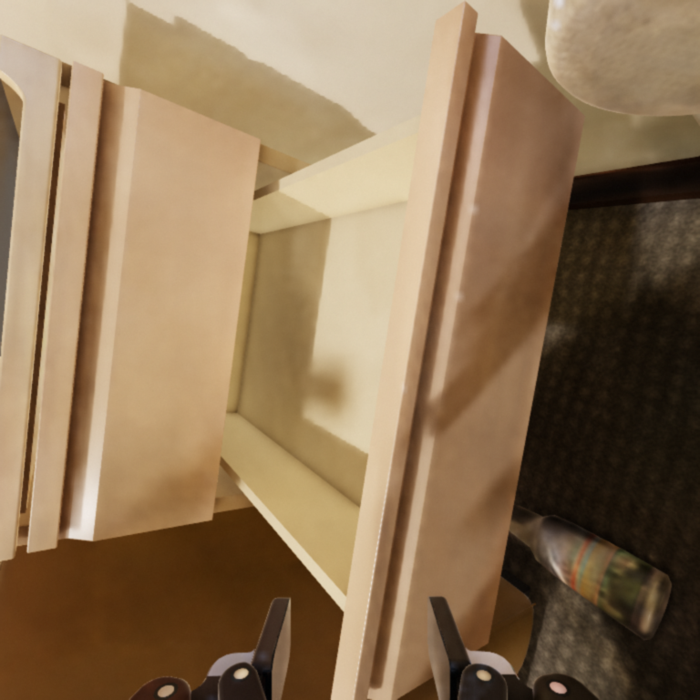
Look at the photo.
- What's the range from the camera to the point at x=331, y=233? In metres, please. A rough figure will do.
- Somewhere near 0.49 meters.
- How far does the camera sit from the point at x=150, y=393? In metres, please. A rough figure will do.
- Estimated at 0.36 meters.
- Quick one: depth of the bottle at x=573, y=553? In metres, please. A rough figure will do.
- Roughly 0.56 meters from the viewpoint.
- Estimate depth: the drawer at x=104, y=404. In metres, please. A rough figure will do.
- About 0.34 meters.
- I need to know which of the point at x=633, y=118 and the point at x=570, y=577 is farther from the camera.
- I think the point at x=570, y=577.
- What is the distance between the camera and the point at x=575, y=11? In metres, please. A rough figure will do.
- Approximately 0.07 meters.
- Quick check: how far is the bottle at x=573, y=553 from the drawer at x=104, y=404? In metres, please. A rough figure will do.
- My estimate is 0.62 meters.
